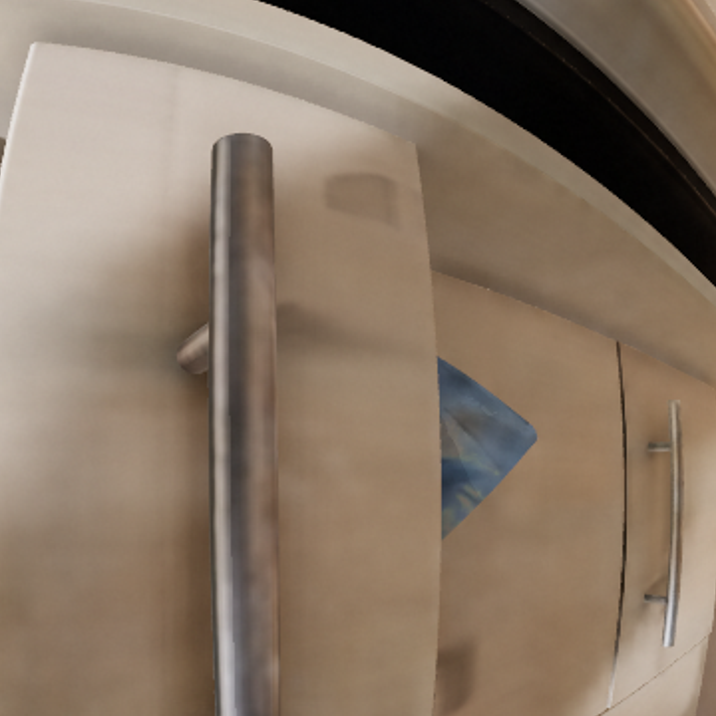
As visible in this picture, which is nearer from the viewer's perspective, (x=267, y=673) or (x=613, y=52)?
(x=267, y=673)

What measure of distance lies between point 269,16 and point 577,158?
0.214m

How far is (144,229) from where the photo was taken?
0.113 meters

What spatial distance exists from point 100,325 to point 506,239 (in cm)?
21.5

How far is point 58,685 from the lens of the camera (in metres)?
0.080

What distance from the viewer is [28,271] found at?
9.6 centimetres

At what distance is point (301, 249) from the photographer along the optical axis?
137 millimetres

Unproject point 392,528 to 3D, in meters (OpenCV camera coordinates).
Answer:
(0.010, 0.044, 0.137)

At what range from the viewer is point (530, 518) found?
11.93 inches

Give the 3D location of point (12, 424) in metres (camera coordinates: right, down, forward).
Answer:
(-0.065, 0.010, 0.088)

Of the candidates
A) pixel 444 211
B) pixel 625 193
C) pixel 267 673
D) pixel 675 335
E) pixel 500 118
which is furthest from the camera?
pixel 675 335

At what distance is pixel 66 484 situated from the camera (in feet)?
0.301

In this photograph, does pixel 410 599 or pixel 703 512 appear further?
pixel 703 512

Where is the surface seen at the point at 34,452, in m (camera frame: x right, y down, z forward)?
(-0.061, 0.016, 0.089)

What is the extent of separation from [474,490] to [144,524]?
0.127 metres

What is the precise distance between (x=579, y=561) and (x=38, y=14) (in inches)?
15.46

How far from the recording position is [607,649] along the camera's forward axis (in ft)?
1.146

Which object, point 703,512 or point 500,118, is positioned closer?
point 500,118

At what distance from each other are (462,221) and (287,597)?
0.193m

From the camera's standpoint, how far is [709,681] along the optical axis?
572mm

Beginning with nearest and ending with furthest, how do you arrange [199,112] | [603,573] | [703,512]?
[199,112], [603,573], [703,512]

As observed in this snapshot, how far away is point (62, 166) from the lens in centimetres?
10.5

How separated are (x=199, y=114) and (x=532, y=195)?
0.485ft
